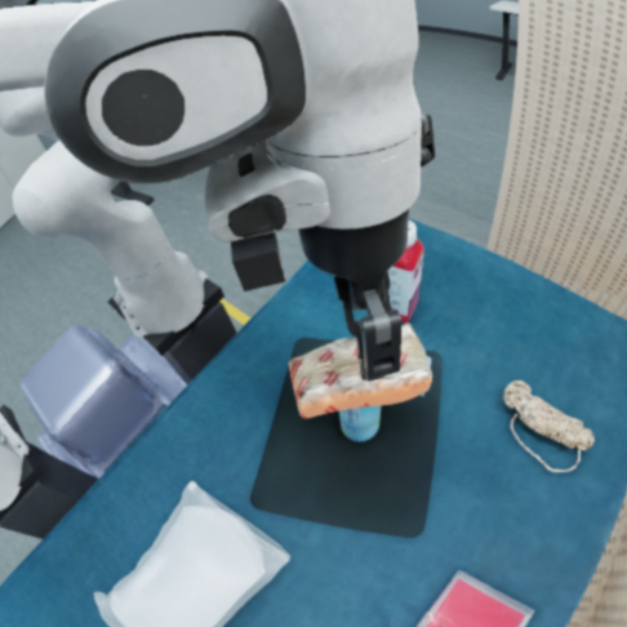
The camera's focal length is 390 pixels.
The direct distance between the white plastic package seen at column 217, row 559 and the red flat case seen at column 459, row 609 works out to 31.7cm.
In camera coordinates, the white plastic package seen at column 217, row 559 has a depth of 40.5cm.
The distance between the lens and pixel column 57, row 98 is 11.1cm.
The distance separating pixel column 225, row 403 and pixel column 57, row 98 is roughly 54.2cm.
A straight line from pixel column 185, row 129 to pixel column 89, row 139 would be 3.9cm long.
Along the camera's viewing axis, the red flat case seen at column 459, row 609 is 36.4cm out.
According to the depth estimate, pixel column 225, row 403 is 60.0cm from the camera.
